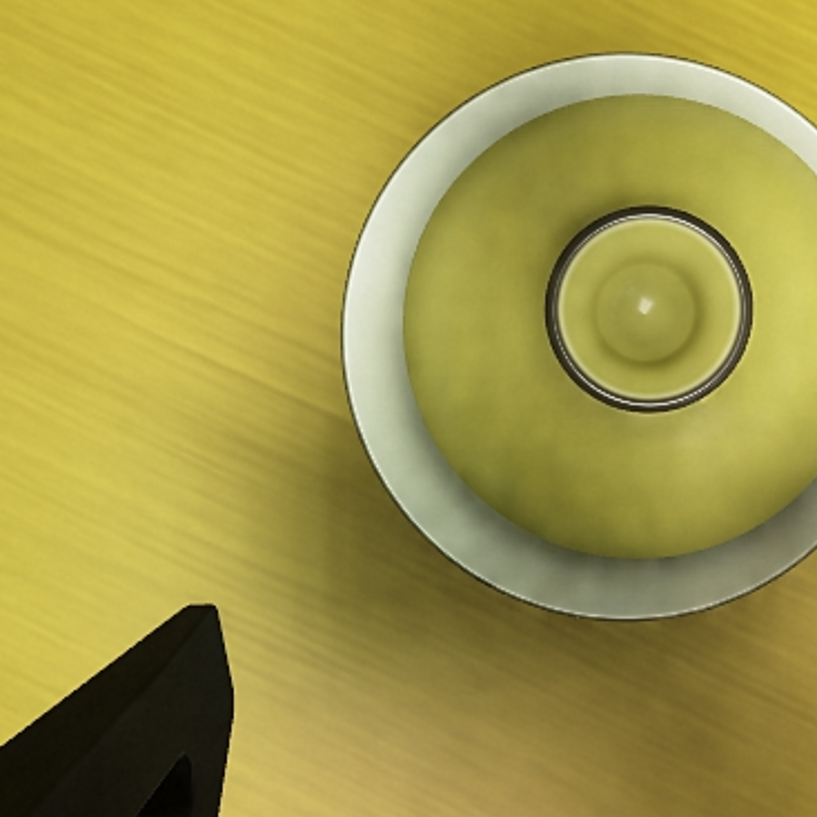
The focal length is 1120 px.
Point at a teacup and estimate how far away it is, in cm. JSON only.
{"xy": [642, 588], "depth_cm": 17.9}
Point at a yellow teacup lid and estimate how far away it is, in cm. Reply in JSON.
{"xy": [720, 346], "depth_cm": 15.1}
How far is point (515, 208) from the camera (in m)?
0.17
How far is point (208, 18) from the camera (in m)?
0.24
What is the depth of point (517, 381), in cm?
16.8
